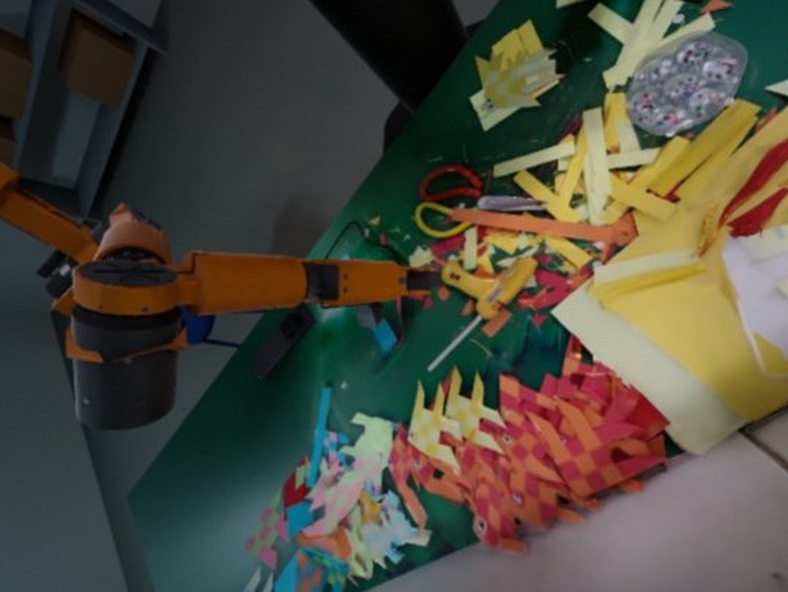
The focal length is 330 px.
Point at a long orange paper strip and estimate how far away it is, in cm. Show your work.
Position in the image: (565, 228)
Opposite edges: (453, 212), (611, 235)
Apparent size = sqrt((611 - 453)^2 + (235 - 212)^2) = 160 px
Actual size: about 21.0 cm
Distance from the camera = focal length * actual size / apparent size = 330 * 21.0 / 160 = 43.3 cm
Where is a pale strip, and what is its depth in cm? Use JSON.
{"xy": [513, 166], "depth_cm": 47.3}
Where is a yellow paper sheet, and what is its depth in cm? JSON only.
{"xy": [762, 375], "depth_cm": 34.3}
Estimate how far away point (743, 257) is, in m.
0.350
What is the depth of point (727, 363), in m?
0.356
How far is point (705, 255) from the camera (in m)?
0.365
